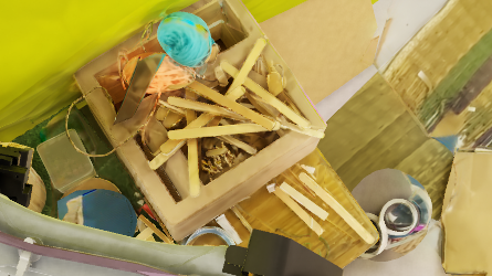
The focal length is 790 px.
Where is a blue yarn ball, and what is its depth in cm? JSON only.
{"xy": [175, 38], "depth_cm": 77.8}
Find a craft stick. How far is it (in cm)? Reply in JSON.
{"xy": [270, 97], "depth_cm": 82.5}
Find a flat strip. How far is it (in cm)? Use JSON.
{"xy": [144, 70], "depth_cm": 79.2}
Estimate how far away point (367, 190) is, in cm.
106.1
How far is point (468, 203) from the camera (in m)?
1.176
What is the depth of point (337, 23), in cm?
115.2
